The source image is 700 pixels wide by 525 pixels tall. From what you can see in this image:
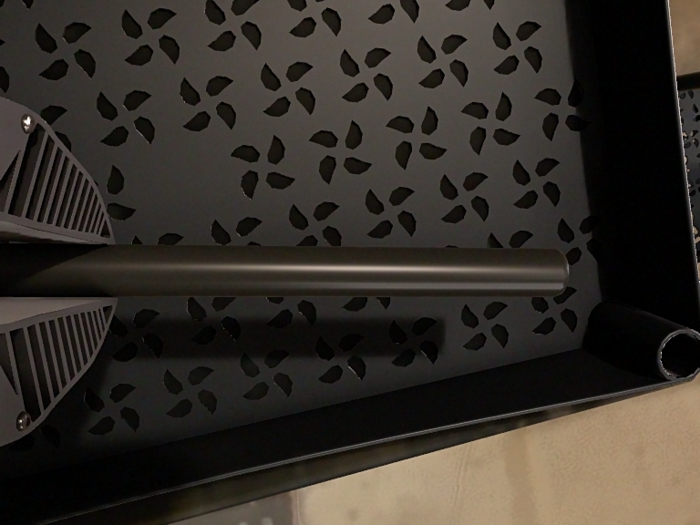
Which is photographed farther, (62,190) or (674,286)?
(674,286)

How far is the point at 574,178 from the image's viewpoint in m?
0.272

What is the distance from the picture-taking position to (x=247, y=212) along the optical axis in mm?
257

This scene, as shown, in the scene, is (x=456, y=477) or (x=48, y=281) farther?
(x=456, y=477)

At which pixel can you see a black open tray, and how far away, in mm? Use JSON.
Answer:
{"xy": [637, 159], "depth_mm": 252}

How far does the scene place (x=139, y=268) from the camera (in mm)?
175

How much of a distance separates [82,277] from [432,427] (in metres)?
0.116

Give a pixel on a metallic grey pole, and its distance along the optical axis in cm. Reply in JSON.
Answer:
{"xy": [241, 267], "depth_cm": 17.8}

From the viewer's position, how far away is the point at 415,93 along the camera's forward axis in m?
0.259

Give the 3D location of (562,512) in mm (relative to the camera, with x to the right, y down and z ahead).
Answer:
(339, 399, 1144)

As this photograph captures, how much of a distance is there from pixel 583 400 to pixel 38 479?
0.189 metres

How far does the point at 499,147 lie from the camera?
0.266 metres

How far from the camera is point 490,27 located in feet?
0.851

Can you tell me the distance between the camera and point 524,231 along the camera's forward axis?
0.900 feet

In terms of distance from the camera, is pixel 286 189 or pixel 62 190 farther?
pixel 286 189

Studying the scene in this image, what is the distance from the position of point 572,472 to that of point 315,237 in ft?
3.310

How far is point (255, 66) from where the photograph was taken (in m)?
0.250

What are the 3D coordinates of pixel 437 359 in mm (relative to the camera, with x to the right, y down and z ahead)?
(34, 37, 275)

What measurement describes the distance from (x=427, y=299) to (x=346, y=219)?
4.3 cm
